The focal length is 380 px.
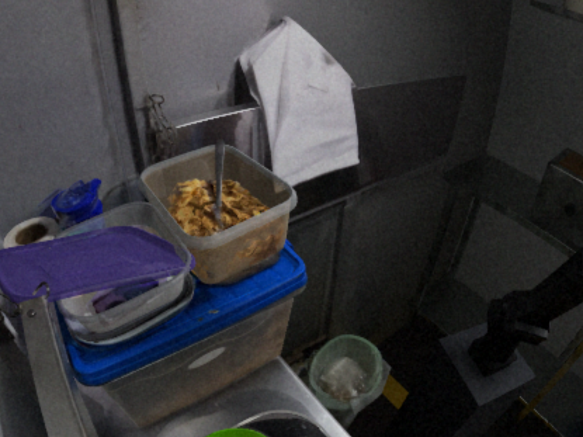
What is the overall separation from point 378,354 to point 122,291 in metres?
0.947

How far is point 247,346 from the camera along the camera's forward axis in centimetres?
47.4

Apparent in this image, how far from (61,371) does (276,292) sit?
0.254m

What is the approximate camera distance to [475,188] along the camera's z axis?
4.084ft

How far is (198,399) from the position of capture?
19.20 inches

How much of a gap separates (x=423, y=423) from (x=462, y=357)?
0.610ft

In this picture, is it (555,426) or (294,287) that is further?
(555,426)

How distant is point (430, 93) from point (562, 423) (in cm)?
139.7

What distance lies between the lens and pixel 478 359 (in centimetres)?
54.8

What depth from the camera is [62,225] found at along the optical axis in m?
0.442

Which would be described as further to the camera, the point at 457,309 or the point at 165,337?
the point at 457,309

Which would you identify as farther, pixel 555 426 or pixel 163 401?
pixel 555 426

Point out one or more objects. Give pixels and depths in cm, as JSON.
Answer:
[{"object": "clear plastic container", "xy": [141, 218], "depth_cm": 45.6}, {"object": "purple plastic lid", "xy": [16, 267], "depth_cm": 32.0}, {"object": "translucent plastic container", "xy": [261, 180], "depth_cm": 49.0}]

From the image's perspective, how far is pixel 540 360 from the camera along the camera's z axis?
1426mm

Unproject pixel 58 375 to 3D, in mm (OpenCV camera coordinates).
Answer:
(-156, 107, 209)

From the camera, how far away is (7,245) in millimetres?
436

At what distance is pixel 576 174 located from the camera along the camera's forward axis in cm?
96.1

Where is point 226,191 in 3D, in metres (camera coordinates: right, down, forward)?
(-0.087, -0.037, 0.513)
